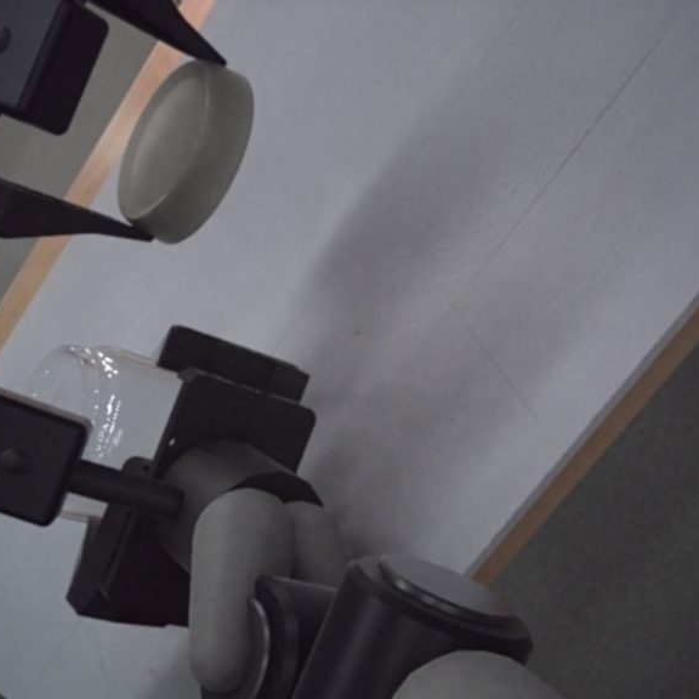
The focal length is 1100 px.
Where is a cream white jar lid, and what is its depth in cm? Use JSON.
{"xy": [211, 120], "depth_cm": 45.8}
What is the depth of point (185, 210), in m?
0.466
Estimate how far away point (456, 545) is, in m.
0.443
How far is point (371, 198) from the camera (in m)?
0.560
